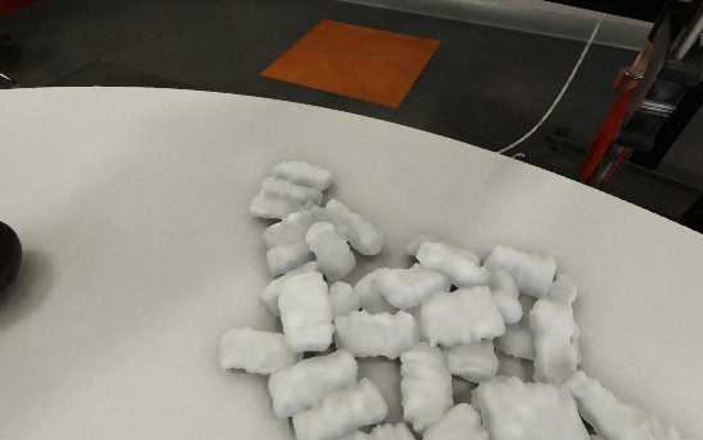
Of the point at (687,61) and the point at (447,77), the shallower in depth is the point at (687,61).
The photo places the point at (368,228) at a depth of six inches.
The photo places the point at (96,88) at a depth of ten inches.
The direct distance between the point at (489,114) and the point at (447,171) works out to fifty-seven inches.
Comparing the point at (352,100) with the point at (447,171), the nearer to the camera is the point at (447,171).
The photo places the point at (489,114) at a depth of sixty inches.
